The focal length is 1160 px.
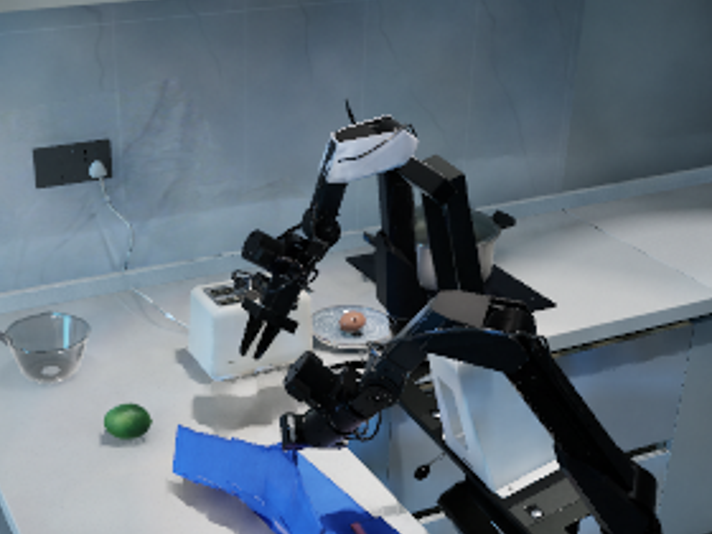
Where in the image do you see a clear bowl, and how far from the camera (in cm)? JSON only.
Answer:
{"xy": [31, 347], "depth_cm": 228.5}

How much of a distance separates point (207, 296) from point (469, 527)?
65.6cm

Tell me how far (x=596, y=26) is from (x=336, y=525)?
1.673m

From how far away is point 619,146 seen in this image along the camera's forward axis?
3.213 metres

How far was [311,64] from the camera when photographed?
265.6 centimetres

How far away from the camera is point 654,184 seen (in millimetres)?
3306

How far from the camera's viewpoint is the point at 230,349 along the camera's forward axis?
2.220 meters

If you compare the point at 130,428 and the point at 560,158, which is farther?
the point at 560,158

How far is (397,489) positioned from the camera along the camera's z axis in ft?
8.154

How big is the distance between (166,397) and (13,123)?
2.193ft

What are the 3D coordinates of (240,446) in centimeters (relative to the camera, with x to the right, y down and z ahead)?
(-18.2, 28.2, 181.0)

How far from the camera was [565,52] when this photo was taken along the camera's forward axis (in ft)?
9.843

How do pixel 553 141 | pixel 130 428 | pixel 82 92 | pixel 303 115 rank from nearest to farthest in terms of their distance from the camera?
pixel 130 428
pixel 82 92
pixel 303 115
pixel 553 141

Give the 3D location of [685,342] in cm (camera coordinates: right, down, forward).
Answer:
(75.6, 17.5, 275.1)

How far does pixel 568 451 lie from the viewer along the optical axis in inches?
59.77

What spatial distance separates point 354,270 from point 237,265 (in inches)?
10.92

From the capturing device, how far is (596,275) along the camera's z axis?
2.790 m

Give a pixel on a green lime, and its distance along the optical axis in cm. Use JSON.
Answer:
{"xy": [118, 420], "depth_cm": 201.4}

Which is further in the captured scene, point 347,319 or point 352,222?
point 352,222
